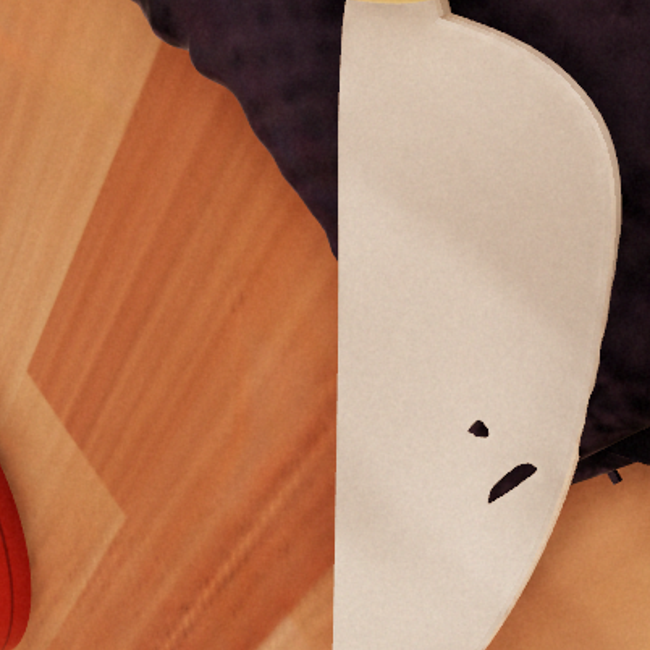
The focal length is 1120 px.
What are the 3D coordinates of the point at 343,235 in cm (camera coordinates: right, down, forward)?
(0.2, -0.8, 9.7)

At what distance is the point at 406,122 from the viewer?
0.089 meters

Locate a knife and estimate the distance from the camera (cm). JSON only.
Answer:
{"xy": [447, 236], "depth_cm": 9.0}

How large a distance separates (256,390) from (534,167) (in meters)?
0.067

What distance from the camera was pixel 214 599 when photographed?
0.162 meters

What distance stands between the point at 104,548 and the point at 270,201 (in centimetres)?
7.6

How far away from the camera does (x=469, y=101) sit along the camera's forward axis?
8.5 cm

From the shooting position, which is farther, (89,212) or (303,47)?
(89,212)

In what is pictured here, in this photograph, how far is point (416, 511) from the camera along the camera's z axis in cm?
10.3

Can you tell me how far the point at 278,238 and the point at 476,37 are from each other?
0.053 m

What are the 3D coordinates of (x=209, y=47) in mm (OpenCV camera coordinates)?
(-11, -27, 109)

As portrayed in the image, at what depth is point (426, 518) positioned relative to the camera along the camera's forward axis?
10.3cm

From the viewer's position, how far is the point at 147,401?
6.31 inches

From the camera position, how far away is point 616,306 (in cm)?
8.4

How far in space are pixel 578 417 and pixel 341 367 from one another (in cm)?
2.3

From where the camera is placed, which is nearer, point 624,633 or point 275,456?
point 624,633

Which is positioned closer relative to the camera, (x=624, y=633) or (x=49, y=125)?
(x=624, y=633)

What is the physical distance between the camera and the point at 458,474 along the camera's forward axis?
0.098 m
